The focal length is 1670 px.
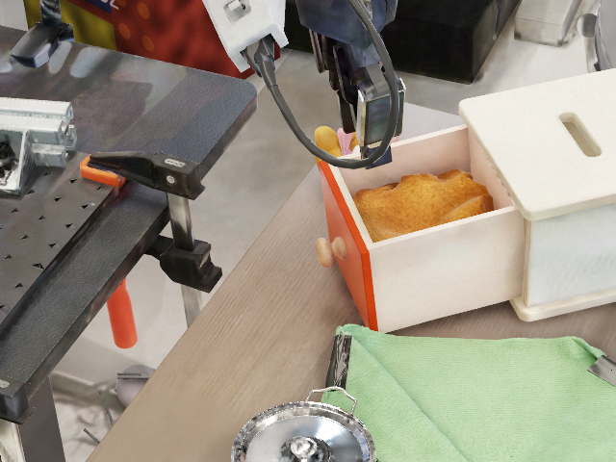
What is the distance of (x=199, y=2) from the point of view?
2.629 m

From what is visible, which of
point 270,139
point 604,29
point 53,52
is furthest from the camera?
point 270,139

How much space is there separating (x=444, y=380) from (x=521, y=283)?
0.344ft

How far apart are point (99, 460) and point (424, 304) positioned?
27.2cm

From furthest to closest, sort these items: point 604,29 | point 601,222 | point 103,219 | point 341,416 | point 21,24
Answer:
point 21,24 → point 604,29 → point 103,219 → point 601,222 → point 341,416

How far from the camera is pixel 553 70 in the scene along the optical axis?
2.779 metres

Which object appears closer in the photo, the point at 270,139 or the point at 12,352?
the point at 12,352

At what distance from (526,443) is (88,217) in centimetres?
39.2

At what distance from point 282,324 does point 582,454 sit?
10.15 inches

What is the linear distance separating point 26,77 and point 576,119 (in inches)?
19.79

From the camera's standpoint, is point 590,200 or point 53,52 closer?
point 590,200

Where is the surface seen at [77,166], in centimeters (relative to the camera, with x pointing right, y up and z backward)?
(-18.9, 5.3, -137.3)

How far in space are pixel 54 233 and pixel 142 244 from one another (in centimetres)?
7.0

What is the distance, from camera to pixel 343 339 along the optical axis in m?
1.250

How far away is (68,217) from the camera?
1.323m

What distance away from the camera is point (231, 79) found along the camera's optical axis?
4.857ft

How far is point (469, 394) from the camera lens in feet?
4.017

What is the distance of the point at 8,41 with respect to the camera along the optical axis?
1.541 meters

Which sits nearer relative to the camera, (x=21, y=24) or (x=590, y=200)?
(x=590, y=200)

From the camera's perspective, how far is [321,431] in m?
1.160

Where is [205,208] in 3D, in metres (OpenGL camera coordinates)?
(-0.156, 0.034, -2.539)

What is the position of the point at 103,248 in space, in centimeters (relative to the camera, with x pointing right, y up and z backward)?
(-16.0, -1.4, -131.0)

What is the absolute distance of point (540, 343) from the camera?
125.9 cm
